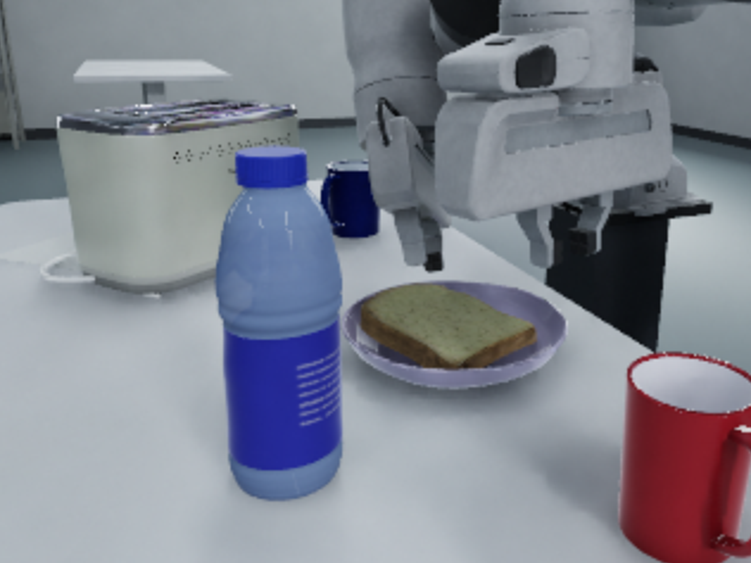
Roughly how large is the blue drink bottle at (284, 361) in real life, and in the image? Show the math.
Actual size ~ 19.0 cm
Edge pixels: (271, 187), (295, 498)
Size in pixels = sqrt((295 - 271)**2 + (498 - 187)**2) = 312 px
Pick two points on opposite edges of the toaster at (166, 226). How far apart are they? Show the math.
Actual size ~ 22.8 cm
Edge pixels: (159, 296), (181, 102)
Size in pixels = sqrt((181 - 159)**2 + (296 - 102)**2) = 195 px
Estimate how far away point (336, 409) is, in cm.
44.3
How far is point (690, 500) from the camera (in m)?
0.373
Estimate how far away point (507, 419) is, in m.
0.532
